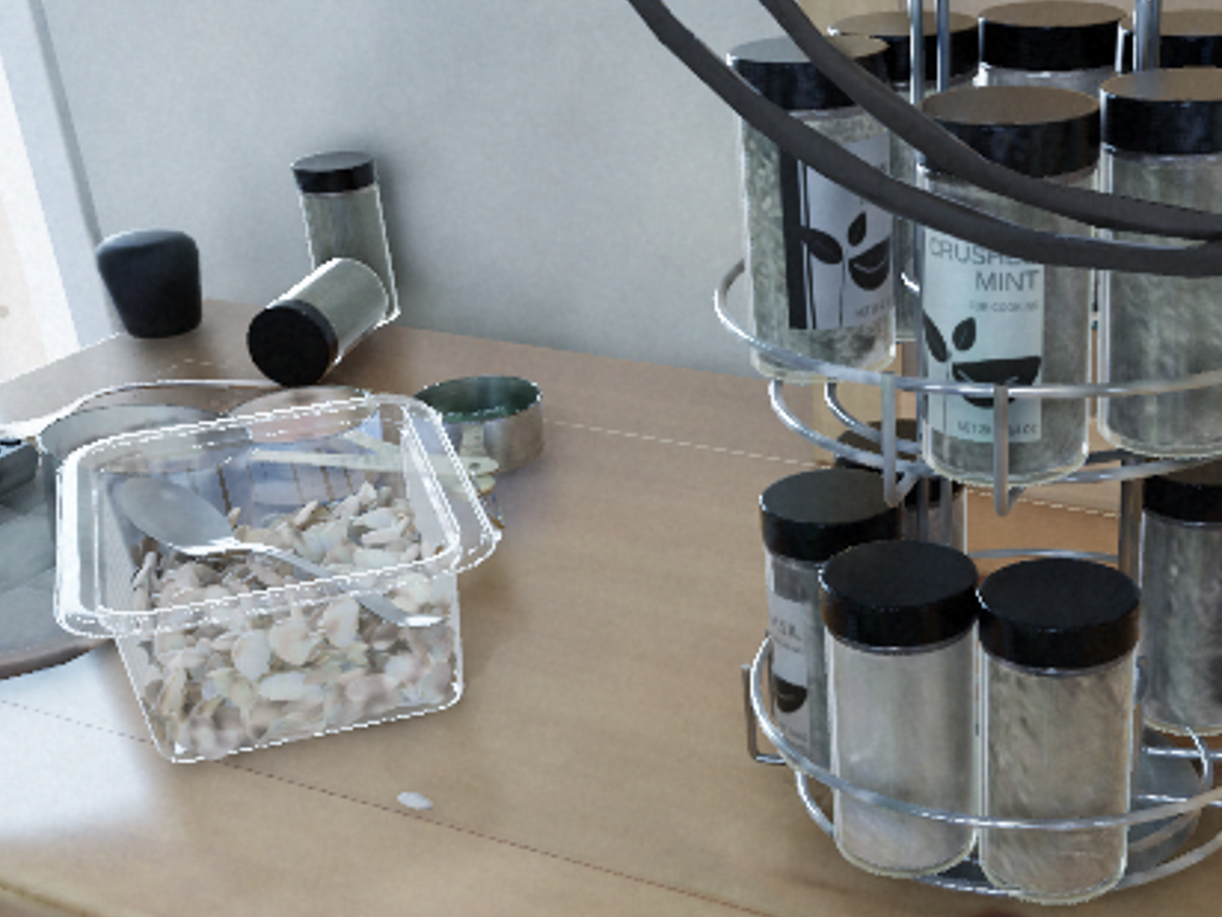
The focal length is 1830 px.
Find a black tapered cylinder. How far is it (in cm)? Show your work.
Position in the image: (170, 304)
Edges: (148, 229), (148, 337)
Size in pixels = 337 - 229 = 108 px
Physical size ≈ 6.0 cm
Depth = focal length * physical size / size in pixels = 1830 * 6.0 / 108 = 101.7 cm
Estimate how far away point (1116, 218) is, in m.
0.26
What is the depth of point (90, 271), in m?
1.16
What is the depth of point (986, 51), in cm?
53.7
